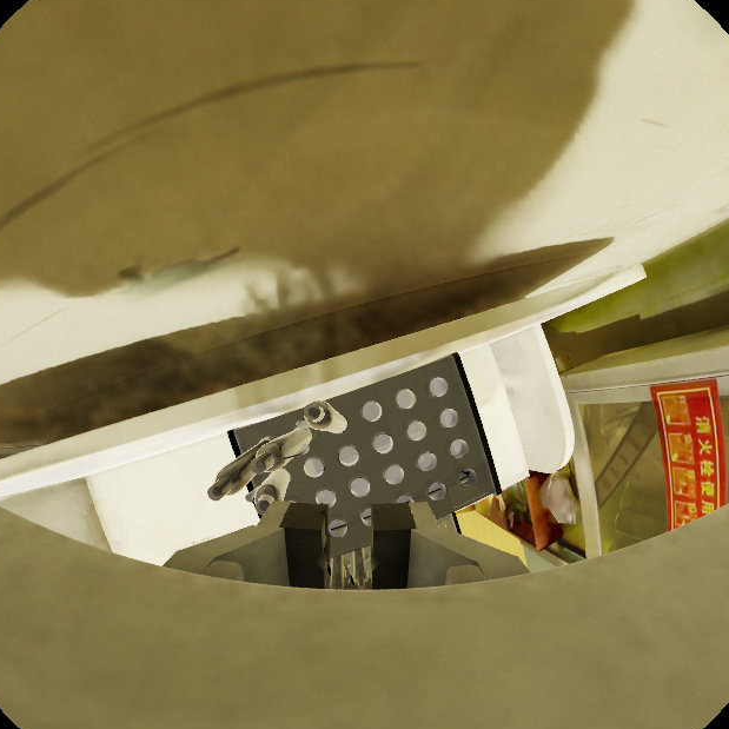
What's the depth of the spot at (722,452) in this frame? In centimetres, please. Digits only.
29.1
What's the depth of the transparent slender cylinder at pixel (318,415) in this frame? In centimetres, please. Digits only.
9.9
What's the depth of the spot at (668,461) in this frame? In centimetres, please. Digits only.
40.5
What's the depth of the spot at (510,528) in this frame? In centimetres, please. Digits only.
115.8
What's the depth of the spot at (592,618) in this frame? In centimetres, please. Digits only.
2.3
